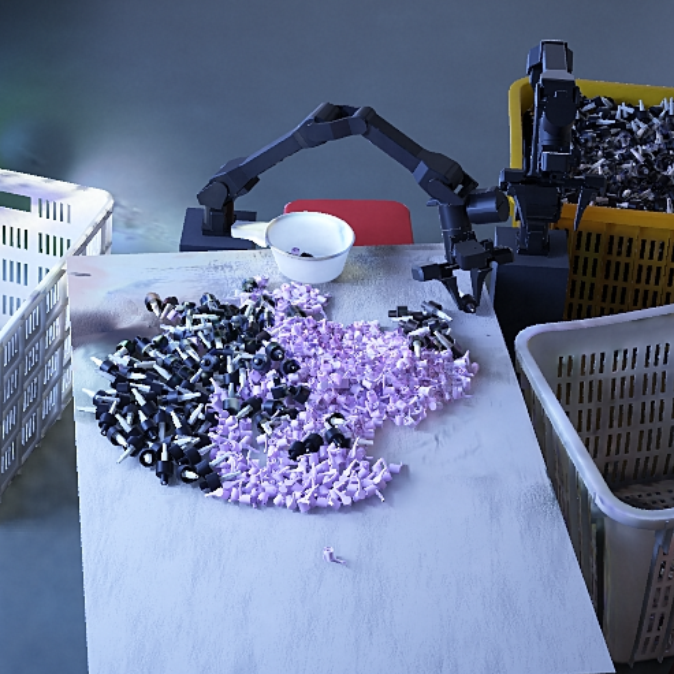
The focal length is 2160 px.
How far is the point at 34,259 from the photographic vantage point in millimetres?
4520

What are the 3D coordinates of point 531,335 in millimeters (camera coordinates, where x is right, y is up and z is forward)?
(362, 3, 4037)

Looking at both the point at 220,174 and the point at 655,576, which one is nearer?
the point at 655,576

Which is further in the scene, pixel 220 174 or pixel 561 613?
pixel 220 174

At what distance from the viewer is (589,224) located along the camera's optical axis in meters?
4.455

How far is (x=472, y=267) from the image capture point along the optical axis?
3965 millimetres

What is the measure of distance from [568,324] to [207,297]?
0.682 metres

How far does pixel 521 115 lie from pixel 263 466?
4.996 ft

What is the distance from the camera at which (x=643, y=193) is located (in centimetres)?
449.0

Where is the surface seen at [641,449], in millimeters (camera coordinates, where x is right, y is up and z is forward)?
(602, -221, 4273)

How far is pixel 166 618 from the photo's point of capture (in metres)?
3.331

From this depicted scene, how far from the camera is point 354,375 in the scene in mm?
3791

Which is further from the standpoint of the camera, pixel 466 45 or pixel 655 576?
pixel 466 45

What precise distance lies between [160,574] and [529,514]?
62.5 cm

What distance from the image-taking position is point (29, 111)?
215.08 inches

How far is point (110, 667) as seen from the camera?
3.237 metres

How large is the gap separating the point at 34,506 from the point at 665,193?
4.826 ft
